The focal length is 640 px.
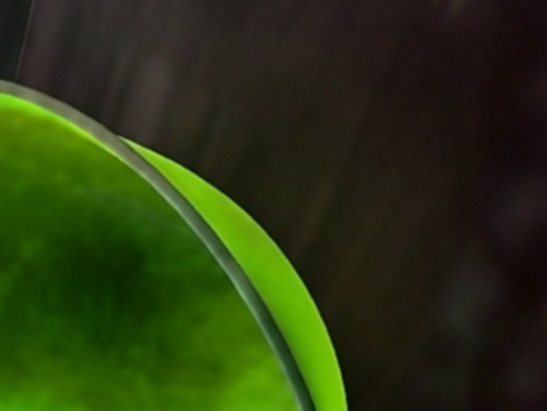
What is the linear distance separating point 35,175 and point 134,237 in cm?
2.5

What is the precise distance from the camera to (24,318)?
0.152 m

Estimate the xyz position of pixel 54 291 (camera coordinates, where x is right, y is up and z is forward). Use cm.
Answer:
(-5.1, -2.0, 15.2)

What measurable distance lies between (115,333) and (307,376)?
0.294 feet

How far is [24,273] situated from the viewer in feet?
0.486

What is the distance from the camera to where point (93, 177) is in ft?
0.418

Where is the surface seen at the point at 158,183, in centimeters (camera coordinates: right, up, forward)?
(-1.3, 0.3, 7.6)

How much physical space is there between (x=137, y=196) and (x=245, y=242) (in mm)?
49

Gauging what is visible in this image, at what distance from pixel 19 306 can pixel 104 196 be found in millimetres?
39

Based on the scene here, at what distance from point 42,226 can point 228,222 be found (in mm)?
68

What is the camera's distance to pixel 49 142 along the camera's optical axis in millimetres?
112

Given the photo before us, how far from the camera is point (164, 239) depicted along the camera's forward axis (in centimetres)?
14.1

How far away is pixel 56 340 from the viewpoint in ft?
0.509

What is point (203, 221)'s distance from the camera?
7.5 centimetres

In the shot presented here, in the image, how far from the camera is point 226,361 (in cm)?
14.1

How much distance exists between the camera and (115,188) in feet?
0.426

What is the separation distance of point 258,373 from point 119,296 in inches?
1.57

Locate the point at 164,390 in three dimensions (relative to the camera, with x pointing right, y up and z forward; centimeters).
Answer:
(-2.6, -4.4, 15.3)
